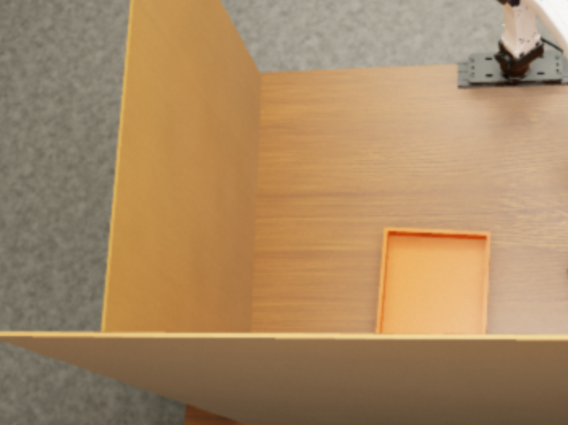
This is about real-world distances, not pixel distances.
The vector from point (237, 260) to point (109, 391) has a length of 1.09 metres.
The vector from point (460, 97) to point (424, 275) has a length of 0.41 metres.
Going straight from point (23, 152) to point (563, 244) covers 1.89 metres.
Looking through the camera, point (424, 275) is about 2.00 metres away.
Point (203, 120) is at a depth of 1.76 metres.
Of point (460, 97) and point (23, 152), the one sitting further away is point (23, 152).
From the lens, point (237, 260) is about 1.96 metres away.
